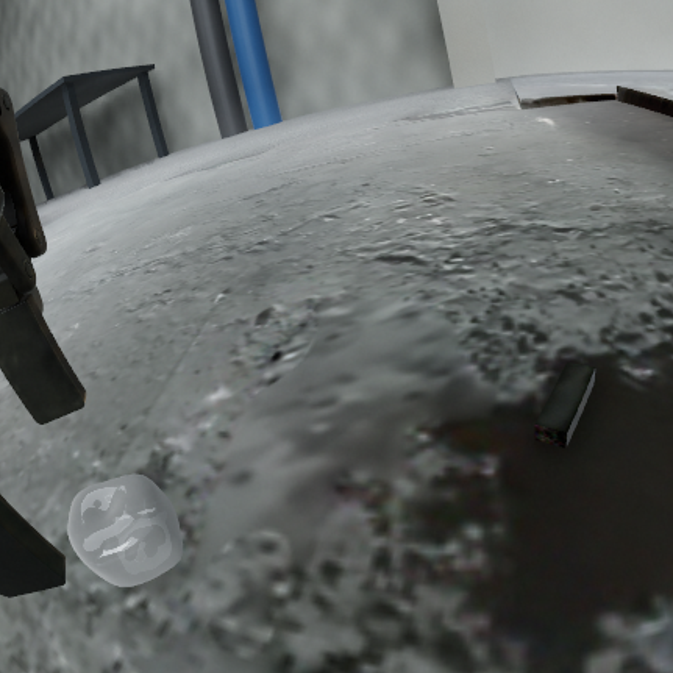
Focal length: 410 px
From the viewpoint of this shot, is the dark rectangular block seen at column 547, row 431 under 63 mm away? Return a boolean. Answer: false
How much is the distance from the dark rectangular block seen at column 547, row 431 to the spot at column 570, row 377, in mm? Answer: 25 mm
Estimate the real-world distance between the spot at column 24, row 295 and the spot at column 27, row 395. Use mm. Answer: 31 mm
Ranking the spot at column 570, row 377 and the spot at column 30, row 377 by distance from the camera, which comes out farther? Answer: the spot at column 570, row 377
Using depth, how far is the spot at column 550, row 441 from the spot at column 17, row 199, in mm? Answer: 186 mm
What is the true 3D distance from the spot at column 30, row 377 to the spot at column 49, row 388, in mm? Answer: 7 mm
Estimate the distance from the camera to the spot at column 49, row 388. Use mm. Answer: 110 mm
What distance is the spot at column 550, row 441 from the camera at, in mm? Answer: 117 mm
